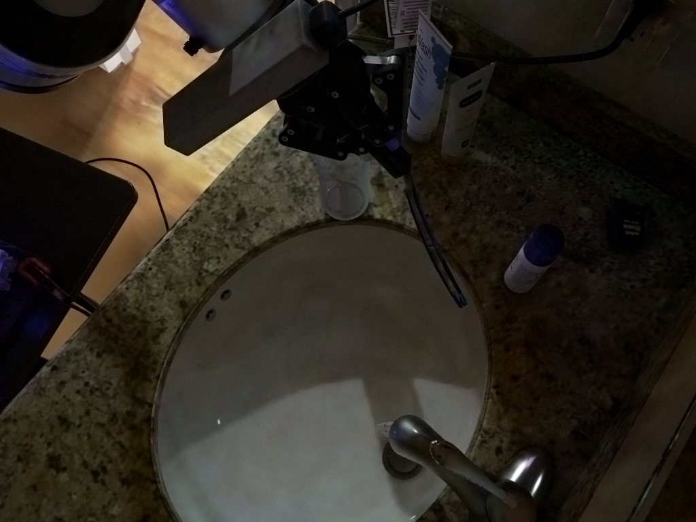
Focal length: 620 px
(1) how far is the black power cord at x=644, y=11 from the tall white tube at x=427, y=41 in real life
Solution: 20.7 cm
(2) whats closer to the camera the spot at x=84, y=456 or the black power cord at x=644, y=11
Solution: the black power cord at x=644, y=11
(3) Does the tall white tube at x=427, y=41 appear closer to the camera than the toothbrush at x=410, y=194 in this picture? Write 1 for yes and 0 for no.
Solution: 0
